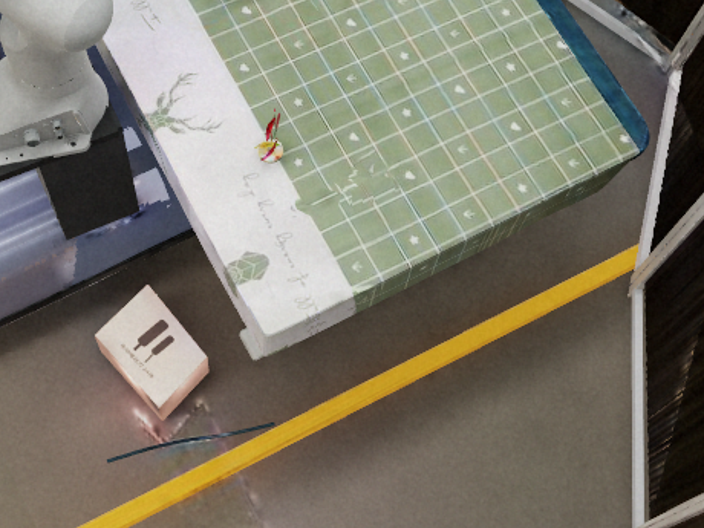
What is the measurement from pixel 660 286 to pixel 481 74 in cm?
73.0

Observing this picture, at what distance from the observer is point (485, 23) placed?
1.954 m

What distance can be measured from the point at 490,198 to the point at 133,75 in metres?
0.600

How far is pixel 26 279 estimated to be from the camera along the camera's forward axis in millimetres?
2173

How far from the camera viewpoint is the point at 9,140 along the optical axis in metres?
1.750

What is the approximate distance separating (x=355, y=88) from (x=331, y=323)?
386 millimetres

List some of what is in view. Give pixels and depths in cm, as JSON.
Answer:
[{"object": "small carton", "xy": [161, 368], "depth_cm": 233.0}]

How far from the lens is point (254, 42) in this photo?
6.243 feet

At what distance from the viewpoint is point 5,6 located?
4.854 ft

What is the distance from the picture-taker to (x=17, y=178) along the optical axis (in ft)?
7.087

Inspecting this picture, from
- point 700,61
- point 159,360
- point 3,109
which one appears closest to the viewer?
point 3,109

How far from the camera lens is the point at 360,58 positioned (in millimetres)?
1909

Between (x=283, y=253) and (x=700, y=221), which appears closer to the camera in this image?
(x=283, y=253)

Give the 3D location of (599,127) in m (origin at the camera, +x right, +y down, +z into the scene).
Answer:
(0.406, -0.224, 1.901)

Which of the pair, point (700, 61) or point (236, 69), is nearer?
point (236, 69)

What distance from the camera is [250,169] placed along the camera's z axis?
5.973ft

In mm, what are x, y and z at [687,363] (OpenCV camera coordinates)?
(634, 188, 2180)

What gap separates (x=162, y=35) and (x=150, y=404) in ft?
2.680
